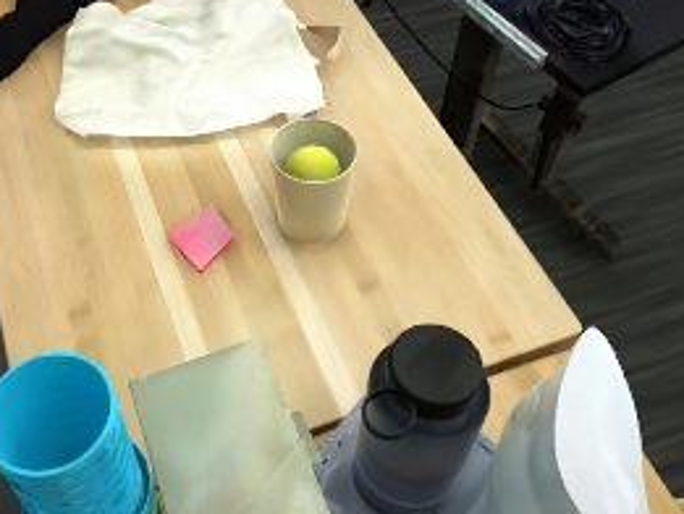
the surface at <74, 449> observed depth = 57.4 centimetres
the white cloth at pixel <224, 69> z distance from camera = 113.0 centimetres
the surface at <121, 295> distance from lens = 92.8 centimetres
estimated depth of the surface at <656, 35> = 140.4 centimetres
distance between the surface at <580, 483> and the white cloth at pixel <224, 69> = 77.5 centimetres
